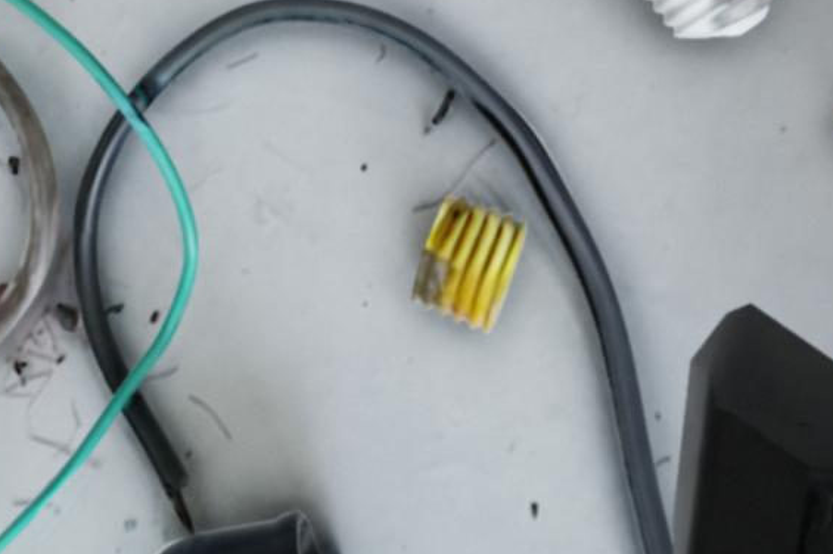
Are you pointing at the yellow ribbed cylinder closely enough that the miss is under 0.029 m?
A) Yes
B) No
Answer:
B) No
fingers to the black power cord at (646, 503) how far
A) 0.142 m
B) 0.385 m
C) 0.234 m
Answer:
A) 0.142 m
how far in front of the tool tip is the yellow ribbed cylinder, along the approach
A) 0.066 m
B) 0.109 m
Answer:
B) 0.109 m
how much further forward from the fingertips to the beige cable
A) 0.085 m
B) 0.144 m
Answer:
B) 0.144 m
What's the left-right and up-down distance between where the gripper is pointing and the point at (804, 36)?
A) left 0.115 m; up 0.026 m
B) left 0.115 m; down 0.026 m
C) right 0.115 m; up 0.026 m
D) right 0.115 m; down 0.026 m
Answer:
C) right 0.115 m; up 0.026 m
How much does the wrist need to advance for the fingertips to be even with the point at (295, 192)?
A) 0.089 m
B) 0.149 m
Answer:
B) 0.149 m
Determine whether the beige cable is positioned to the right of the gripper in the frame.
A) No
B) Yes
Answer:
A) No
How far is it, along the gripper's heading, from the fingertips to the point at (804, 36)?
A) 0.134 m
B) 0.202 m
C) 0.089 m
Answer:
A) 0.134 m
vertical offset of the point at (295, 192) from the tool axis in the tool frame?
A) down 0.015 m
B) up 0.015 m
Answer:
A) down 0.015 m
